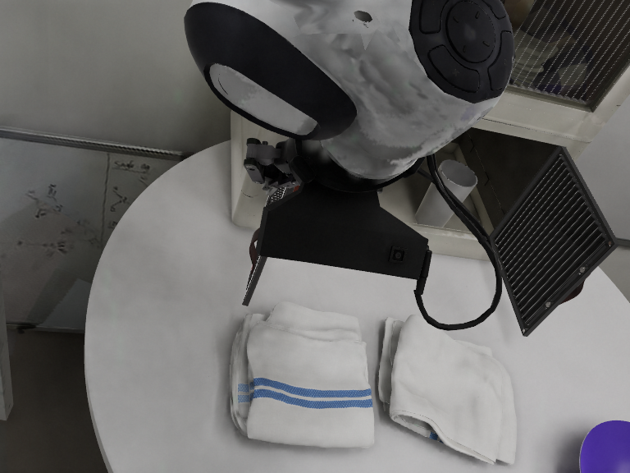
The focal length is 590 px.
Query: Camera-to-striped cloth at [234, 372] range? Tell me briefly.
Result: Roughly 70.2 centimeters.
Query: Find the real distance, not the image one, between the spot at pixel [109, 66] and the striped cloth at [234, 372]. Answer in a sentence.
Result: It's about 61.4 centimeters.
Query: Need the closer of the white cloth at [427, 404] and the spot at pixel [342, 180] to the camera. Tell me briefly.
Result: Looks like the spot at pixel [342, 180].
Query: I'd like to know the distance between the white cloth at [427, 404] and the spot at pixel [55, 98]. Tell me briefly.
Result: About 82.4 centimeters.
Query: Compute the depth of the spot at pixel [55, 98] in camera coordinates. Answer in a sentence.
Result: It's 105.6 centimeters away.
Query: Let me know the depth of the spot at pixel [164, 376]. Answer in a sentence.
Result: I'd say 69.1 centimeters.
